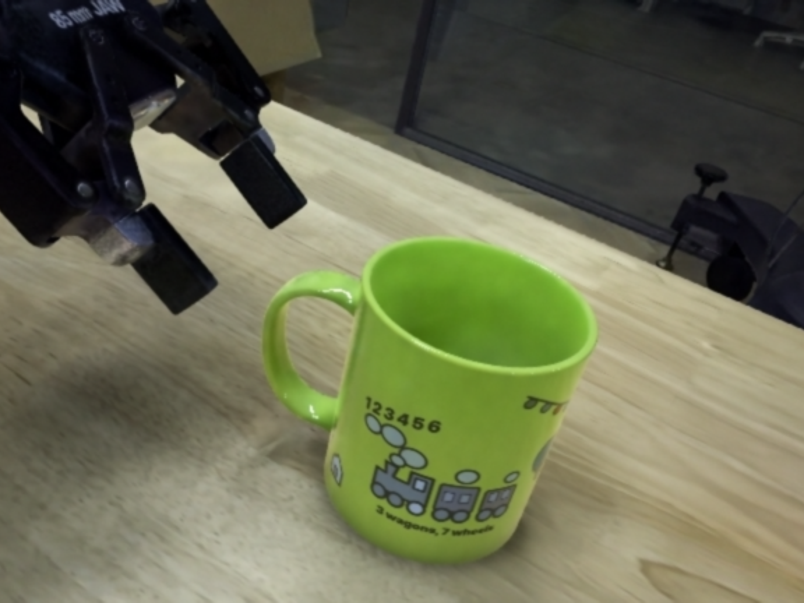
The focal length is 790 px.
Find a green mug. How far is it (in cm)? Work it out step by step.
Position in the image: (494, 342)
Opposite edges: (264, 320), (551, 445)
Size in the image = sqrt((551 - 264)^2 + (445 - 320)^2) = 313 px
Actual size ≈ 11.9 cm
Distance from the camera = focal length * actual size / size in the image = 790 * 11.9 / 313 = 30.0 cm
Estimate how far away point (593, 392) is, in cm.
40.9
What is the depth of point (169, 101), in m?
0.303
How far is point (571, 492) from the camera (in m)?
0.346
